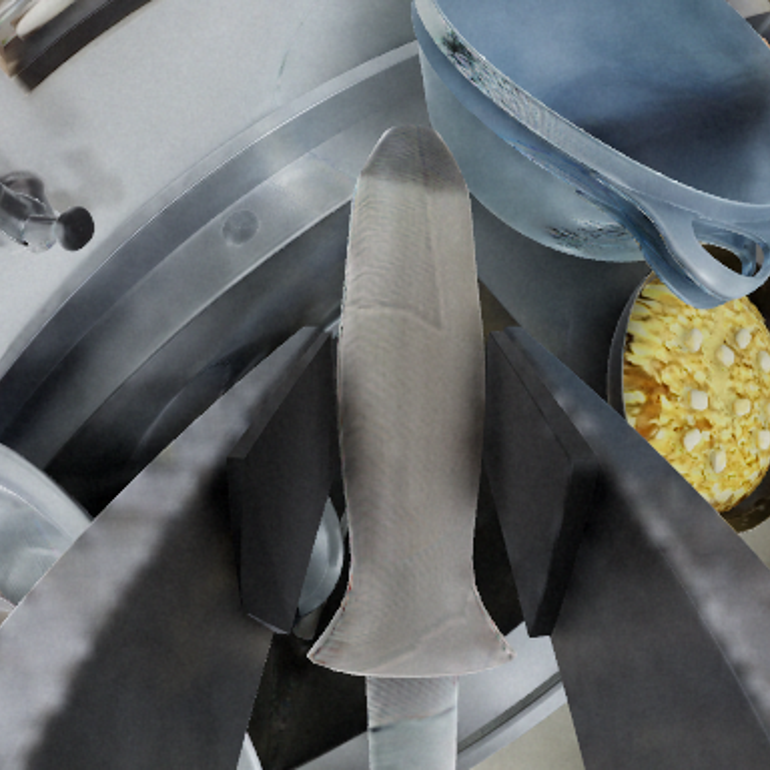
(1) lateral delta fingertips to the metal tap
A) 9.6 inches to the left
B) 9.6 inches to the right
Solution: A)
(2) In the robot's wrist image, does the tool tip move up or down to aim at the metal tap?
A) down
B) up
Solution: B)
